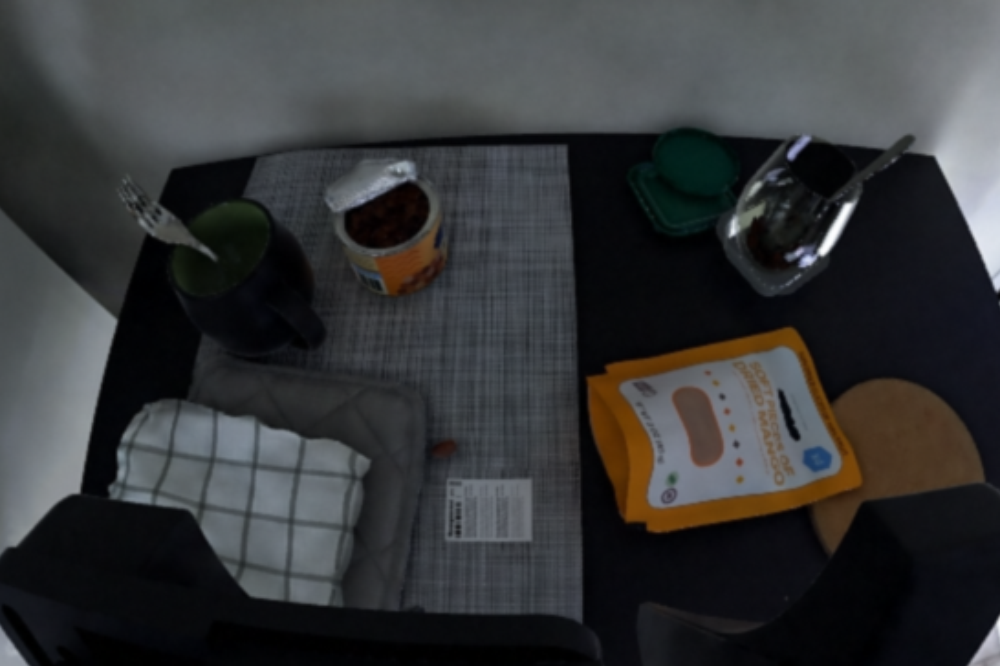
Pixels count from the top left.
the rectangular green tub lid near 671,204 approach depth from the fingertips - 41 centimetres
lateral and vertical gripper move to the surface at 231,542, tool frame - left 21 centimetres, down 14 centimetres
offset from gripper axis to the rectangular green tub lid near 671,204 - right 13 centimetres, up 5 centimetres
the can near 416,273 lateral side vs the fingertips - left
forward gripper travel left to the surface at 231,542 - 17 centimetres
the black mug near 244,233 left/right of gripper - left
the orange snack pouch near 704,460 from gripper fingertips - 25 centimetres
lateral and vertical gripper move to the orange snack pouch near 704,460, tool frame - right 12 centimetres, down 9 centimetres
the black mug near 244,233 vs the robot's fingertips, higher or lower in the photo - higher
